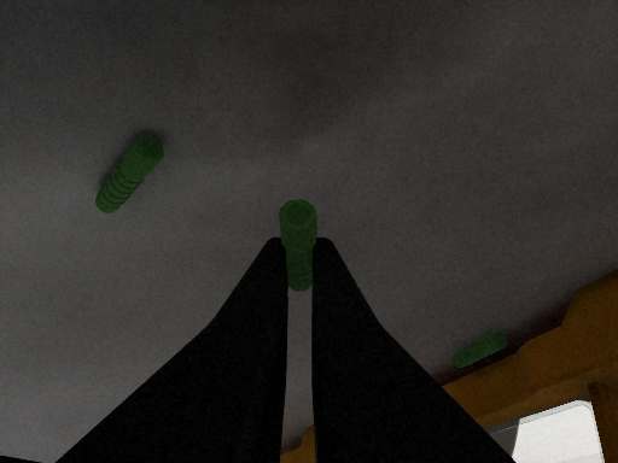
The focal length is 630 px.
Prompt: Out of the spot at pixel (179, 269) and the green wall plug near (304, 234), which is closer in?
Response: The green wall plug near (304, 234), by the look of it.

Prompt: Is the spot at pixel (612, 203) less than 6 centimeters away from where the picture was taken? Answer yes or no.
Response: no

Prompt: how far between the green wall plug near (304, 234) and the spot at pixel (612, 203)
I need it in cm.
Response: approx 8.4 centimeters

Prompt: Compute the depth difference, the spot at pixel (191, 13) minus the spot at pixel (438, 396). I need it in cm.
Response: Around 3.5 centimeters deeper.

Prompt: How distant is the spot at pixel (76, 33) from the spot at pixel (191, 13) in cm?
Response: Looks like 2.0 centimeters.

